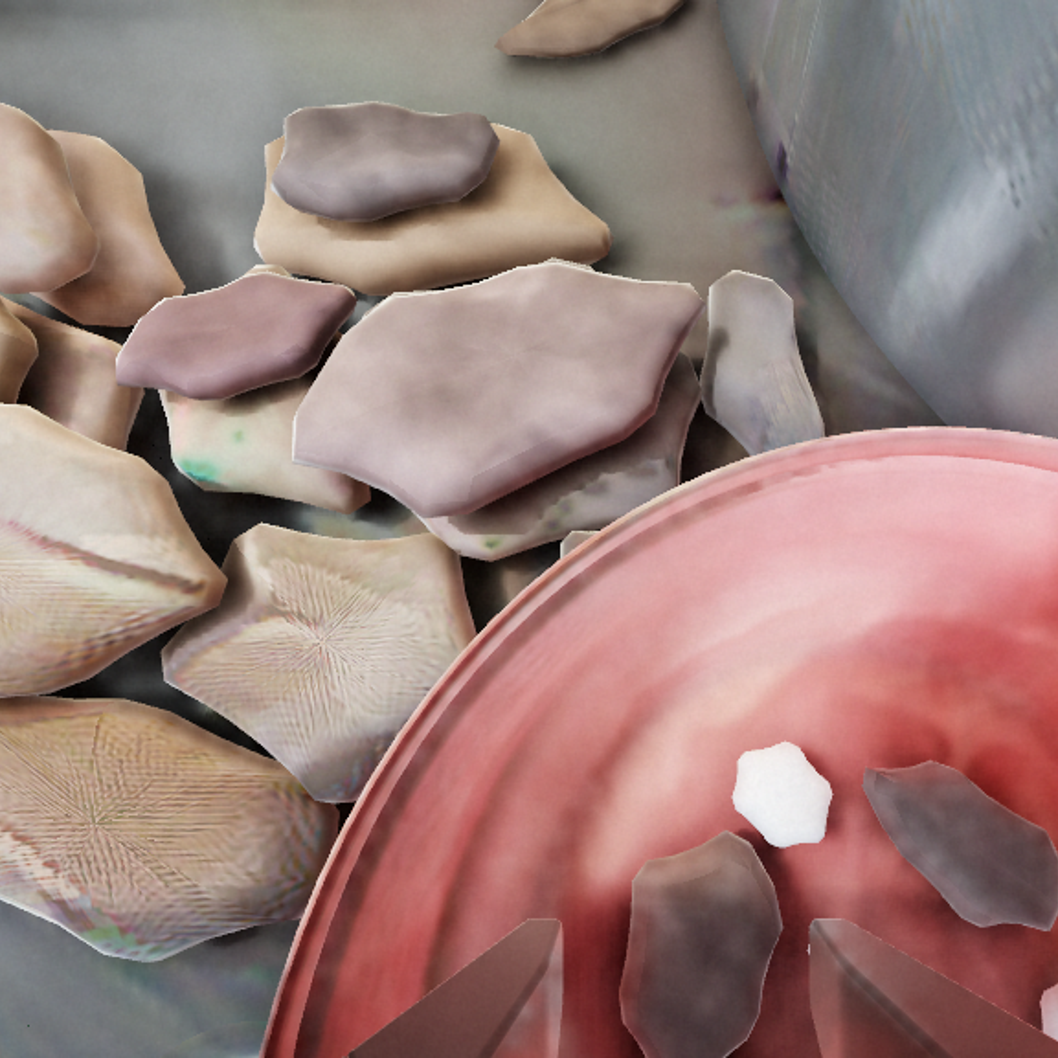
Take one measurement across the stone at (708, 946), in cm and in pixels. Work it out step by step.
Physical size: about 1.9 cm
Endpoints: (628, 937), (771, 954)
Apparent size = sqrt((771 - 628)^2 + (954 - 937)^2) = 144 px
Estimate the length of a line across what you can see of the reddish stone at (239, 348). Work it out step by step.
Physical size: about 1.5 cm
Endpoints: (222, 286), (250, 389)
Apparent size = sqrt((250 - 222)^2 + (389 - 286)^2) = 107 px
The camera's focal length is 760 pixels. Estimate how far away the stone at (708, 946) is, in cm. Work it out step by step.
Distance = focal length * physical size / apparent size = 760 * 1.9 / 144 = 10.0 cm
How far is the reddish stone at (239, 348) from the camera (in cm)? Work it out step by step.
Distance = focal length * physical size / apparent size = 760 * 1.5 / 107 = 10.7 cm
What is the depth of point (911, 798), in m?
0.108
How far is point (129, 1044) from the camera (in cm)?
10.1
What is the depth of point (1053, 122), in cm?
7.5
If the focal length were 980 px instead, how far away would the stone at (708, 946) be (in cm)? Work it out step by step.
Distance = focal length * physical size / apparent size = 980 * 1.9 / 144 = 12.9 cm
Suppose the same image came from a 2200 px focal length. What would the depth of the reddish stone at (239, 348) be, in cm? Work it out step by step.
Distance = focal length * physical size / apparent size = 2200 * 1.5 / 107 = 30.8 cm
